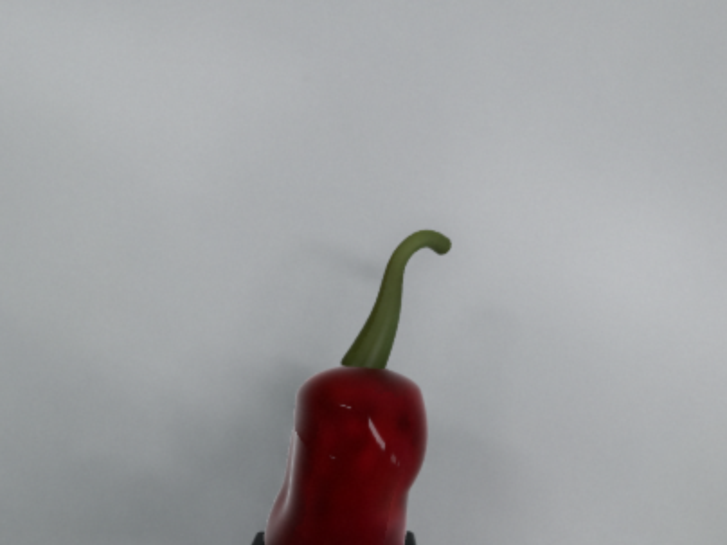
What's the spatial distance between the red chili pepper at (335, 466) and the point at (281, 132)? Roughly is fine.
0.14 m

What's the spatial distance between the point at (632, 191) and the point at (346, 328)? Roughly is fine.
0.13 m

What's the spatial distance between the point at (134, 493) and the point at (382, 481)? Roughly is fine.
0.14 m

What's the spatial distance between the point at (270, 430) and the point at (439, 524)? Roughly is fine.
0.08 m

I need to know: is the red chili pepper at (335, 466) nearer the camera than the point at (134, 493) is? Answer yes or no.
Yes

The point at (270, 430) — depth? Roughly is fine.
0.22 m

